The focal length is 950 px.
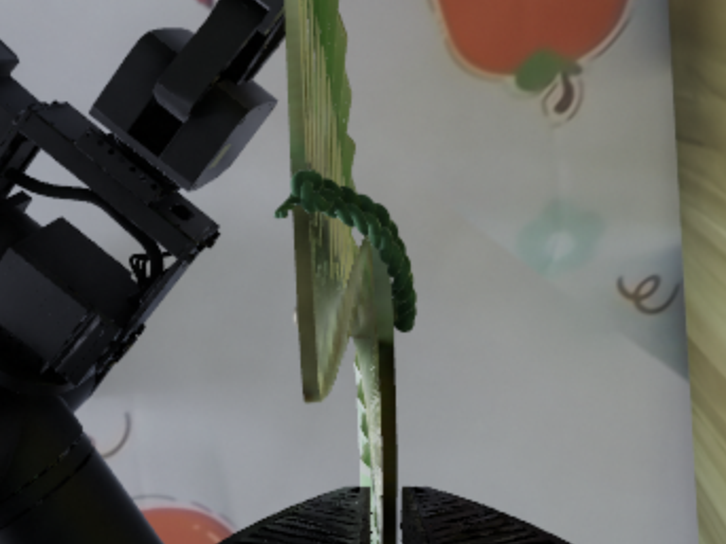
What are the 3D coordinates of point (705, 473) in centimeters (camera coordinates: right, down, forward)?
(19.6, 11.4, 55.2)

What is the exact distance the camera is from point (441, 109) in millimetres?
525

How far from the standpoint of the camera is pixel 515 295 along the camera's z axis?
55.8 centimetres

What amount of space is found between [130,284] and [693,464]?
1.183 feet

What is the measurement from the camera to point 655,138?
1.741 ft

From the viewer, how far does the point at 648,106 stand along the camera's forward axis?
0.527 metres

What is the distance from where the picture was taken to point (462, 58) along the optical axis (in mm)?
519

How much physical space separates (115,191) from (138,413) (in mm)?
208

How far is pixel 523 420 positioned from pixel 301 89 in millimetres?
428

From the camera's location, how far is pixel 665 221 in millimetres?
544

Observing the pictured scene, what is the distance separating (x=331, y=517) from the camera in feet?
0.575

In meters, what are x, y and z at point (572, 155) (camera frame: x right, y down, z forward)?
(0.117, -0.065, 0.533)

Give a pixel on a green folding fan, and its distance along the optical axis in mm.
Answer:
(335,267), 194 mm

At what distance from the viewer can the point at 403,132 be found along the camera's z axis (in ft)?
1.735
